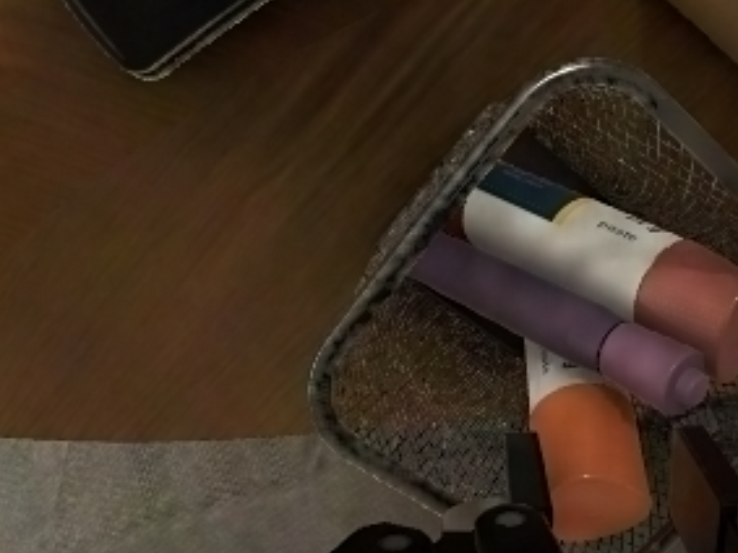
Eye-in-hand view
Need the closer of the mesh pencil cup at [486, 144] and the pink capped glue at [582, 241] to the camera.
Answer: the mesh pencil cup
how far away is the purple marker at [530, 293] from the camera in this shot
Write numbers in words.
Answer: one hundred ninety-nine millimetres
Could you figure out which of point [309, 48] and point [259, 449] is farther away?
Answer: point [259, 449]
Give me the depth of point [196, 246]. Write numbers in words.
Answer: two hundred fifty-eight millimetres
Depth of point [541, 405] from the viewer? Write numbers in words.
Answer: one hundred ninety-two millimetres
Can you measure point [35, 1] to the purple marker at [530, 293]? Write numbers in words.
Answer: one hundred seventy-eight millimetres
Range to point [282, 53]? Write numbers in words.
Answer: two hundred forty millimetres
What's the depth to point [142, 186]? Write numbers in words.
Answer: two hundred fifty-one millimetres
